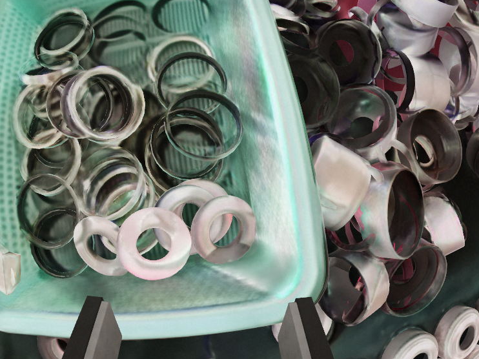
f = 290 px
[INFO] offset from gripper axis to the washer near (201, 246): Left 1 mm; down 50 mm
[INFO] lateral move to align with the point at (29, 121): Left 185 mm
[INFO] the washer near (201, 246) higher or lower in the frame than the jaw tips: Higher
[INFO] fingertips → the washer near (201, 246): 119 mm
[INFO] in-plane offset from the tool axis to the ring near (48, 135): Left 152 mm; up 23 mm
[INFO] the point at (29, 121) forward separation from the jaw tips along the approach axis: 195 mm
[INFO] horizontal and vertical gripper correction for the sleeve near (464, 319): Right 287 mm; down 129 mm
